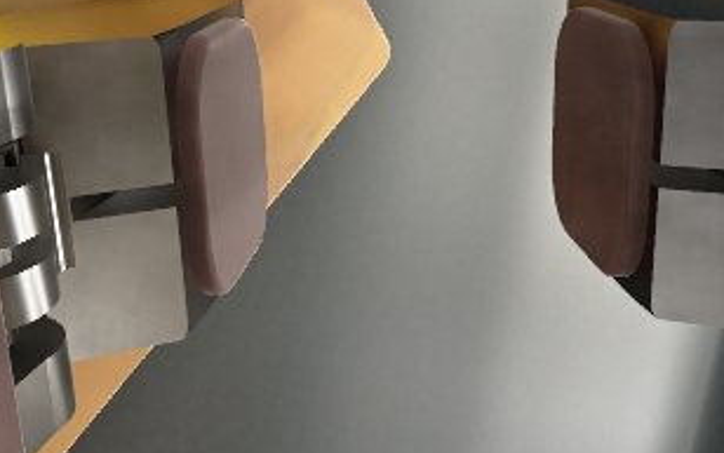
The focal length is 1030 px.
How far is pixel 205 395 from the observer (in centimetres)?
17.6

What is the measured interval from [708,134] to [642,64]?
0.01m

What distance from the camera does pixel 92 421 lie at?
16.0 cm

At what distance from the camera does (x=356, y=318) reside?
199 millimetres

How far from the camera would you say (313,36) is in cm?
17.2

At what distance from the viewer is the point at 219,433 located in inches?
7.08

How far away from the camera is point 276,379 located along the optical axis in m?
0.19

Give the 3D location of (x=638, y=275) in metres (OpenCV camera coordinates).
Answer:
(0.032, 0.006, 0.117)

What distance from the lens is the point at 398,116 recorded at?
0.642 ft

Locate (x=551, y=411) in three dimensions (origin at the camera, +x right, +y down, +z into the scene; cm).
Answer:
(4.8, 4.7, 25.9)

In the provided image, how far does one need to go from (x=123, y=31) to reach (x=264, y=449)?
102 millimetres

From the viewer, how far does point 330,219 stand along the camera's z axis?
0.618 feet

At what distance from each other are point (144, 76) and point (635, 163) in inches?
2.06

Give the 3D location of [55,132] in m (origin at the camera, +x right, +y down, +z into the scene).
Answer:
(-0.030, -0.009, 0.102)

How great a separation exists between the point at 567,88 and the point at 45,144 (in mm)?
66

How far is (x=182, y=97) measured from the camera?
108 millimetres
